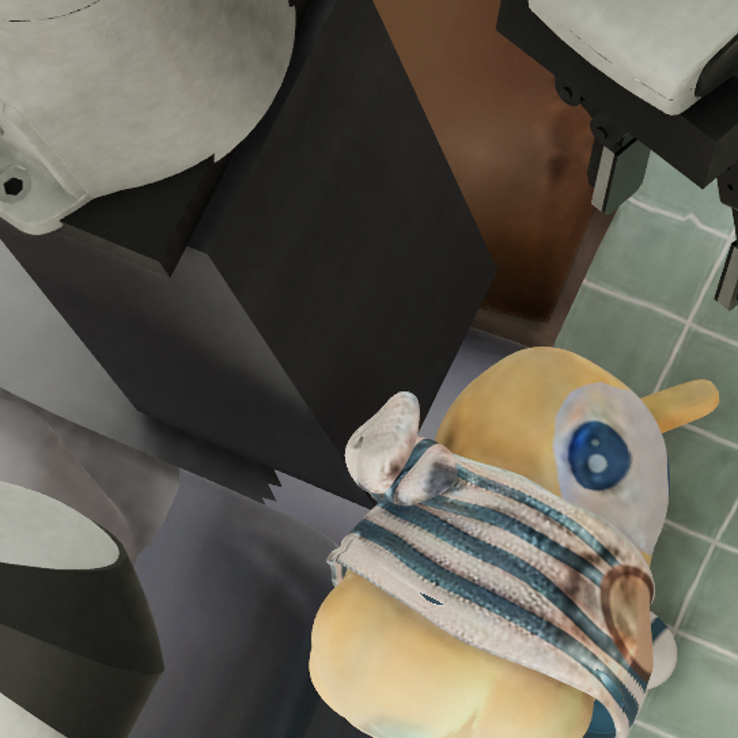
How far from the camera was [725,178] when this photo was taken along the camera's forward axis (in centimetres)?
133.3

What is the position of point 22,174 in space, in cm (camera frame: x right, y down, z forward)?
(-14.2, -8.0, 158.6)

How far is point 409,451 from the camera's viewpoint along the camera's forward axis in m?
1.429

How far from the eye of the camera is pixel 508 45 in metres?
2.157

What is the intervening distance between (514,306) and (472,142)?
3.98 inches

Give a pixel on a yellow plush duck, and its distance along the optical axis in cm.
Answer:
(470, 619), 139.1 cm

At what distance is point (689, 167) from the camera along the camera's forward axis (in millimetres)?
1235

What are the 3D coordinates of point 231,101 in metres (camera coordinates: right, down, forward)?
(-0.056, -0.108, 1.563)

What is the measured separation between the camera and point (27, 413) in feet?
5.113

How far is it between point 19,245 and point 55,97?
0.234 m

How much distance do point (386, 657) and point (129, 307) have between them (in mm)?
400

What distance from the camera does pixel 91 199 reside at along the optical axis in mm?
1578

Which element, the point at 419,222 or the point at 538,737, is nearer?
the point at 538,737

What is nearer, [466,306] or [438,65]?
[466,306]

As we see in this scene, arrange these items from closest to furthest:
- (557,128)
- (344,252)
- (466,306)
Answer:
(344,252)
(466,306)
(557,128)

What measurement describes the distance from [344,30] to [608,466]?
28.5cm

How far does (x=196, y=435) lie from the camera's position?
6.446 feet

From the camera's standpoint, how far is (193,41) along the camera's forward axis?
1.521 metres
